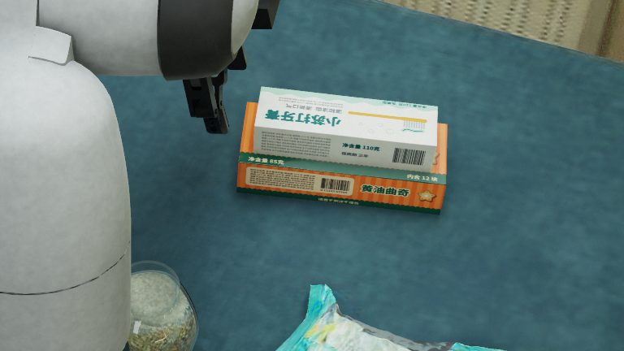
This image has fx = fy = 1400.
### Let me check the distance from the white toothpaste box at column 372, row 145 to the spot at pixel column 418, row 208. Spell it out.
ten centimetres

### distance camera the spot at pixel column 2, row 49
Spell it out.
seventy-four centimetres

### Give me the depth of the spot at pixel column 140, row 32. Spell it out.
seventy-five centimetres

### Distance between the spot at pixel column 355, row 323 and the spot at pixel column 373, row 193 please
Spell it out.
eighteen centimetres

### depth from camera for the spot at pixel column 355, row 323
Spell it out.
one hundred thirty-seven centimetres

